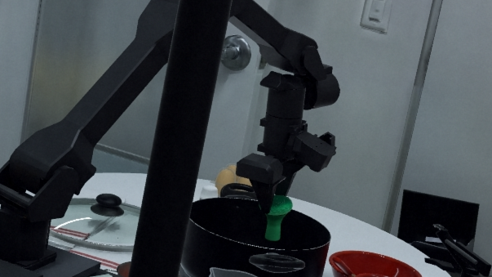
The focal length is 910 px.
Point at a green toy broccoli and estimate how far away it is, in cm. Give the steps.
Pixel: (272, 231)
Opposite edges: (267, 239), (284, 196)
Apparent size = sqrt((284 - 267)**2 + (239 - 196)**2) = 46 px
True size ~ 7.7 cm
Depth = focal length * true size / apparent size = 910 * 7.7 / 46 = 152.3 cm
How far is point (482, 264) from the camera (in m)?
1.102
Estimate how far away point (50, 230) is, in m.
1.516
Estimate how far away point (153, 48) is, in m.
1.120
